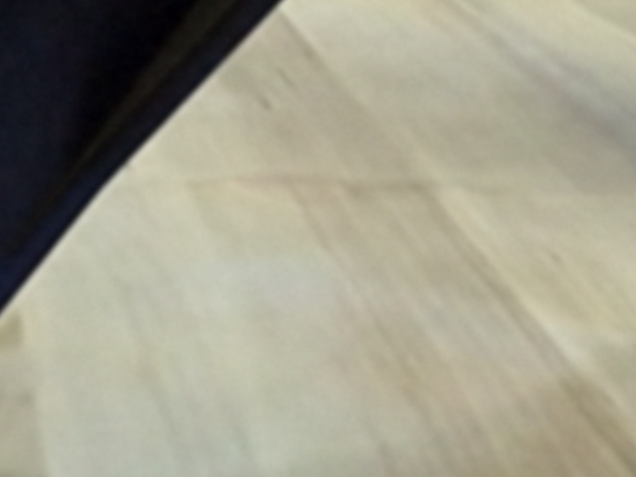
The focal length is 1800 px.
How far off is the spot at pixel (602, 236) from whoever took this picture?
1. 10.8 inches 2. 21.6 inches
2

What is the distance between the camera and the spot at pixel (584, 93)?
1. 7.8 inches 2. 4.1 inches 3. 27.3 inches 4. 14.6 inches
3

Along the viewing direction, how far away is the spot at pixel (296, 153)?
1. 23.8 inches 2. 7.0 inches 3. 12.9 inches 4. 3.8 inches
1

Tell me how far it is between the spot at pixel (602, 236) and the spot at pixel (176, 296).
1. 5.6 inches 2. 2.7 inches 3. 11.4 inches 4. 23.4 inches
1

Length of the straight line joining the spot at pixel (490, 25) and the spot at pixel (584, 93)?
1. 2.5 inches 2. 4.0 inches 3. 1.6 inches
2

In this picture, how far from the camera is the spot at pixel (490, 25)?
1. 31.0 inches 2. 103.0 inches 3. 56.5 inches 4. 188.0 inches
1

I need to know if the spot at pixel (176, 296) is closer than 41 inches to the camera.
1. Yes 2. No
1

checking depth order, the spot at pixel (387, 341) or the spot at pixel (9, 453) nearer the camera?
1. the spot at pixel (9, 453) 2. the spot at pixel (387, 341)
1

